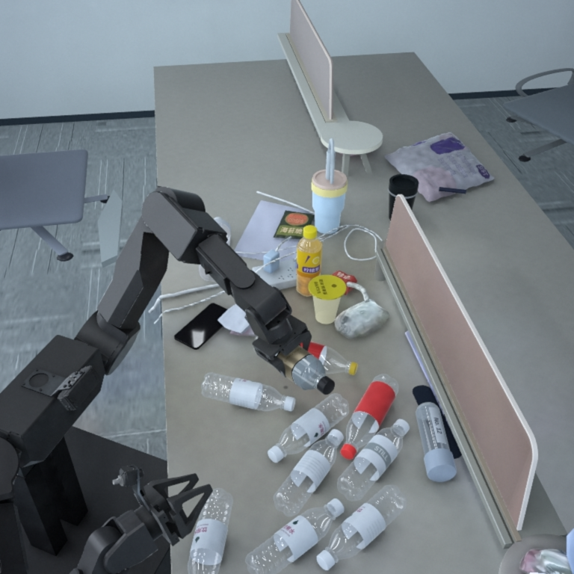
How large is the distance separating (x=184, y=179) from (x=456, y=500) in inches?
55.05

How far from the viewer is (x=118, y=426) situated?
2.42 meters

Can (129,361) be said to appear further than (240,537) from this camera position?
Yes

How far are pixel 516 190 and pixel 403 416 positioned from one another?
3.529ft

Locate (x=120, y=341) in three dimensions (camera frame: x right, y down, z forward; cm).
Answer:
(-37.6, 12.4, 154.1)

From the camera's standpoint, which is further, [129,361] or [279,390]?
[129,361]

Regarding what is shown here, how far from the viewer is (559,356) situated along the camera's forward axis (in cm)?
166.6

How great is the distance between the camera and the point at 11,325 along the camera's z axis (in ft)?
9.25

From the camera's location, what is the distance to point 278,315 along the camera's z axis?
4.400 feet

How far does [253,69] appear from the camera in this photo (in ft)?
9.84

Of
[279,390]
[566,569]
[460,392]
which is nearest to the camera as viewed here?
[566,569]

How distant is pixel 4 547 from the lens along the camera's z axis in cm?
121.2

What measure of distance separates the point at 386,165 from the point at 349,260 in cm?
56.5

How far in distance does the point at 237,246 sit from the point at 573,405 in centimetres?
99.5

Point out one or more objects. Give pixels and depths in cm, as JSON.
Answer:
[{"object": "light blue tumbler", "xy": [332, 182], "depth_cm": 193.9}, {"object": "pink partition", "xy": [319, 71], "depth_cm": 244.1}, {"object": "black phone", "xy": [208, 321], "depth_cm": 174.1}, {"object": "clear bottle", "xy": [380, 403], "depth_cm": 147.6}]

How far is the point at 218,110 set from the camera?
268.6 cm

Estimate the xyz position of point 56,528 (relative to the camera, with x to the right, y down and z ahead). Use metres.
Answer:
(-0.594, 0.623, 1.758)

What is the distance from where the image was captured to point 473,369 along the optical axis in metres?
1.28
